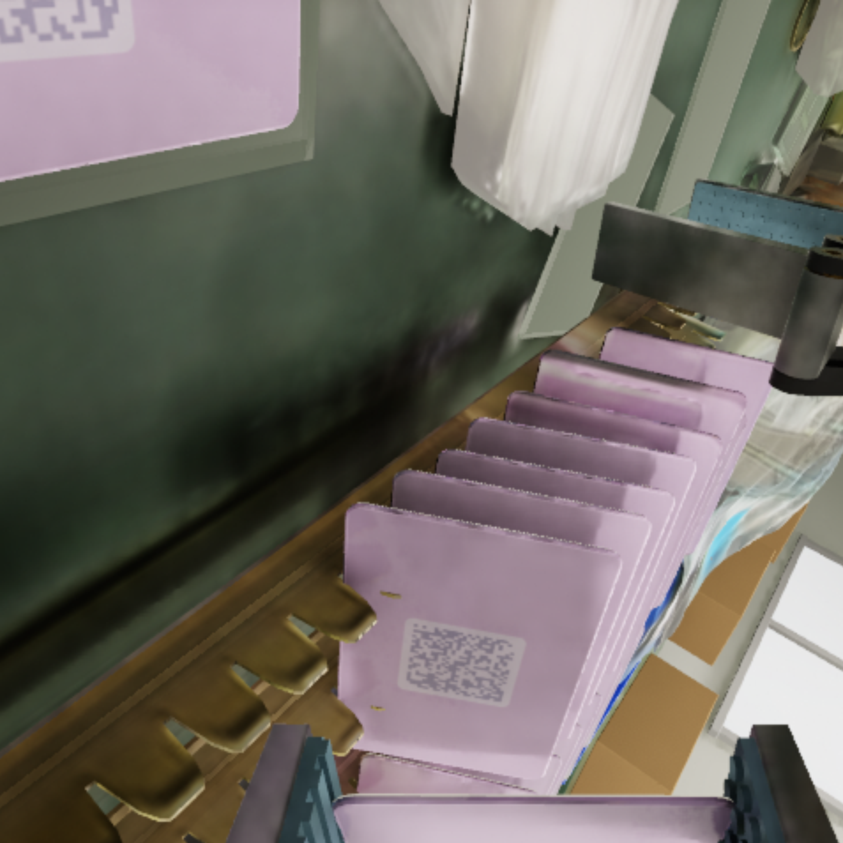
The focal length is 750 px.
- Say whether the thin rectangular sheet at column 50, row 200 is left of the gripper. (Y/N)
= Y
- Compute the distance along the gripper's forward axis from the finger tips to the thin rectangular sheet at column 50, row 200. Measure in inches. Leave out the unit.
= 1.5
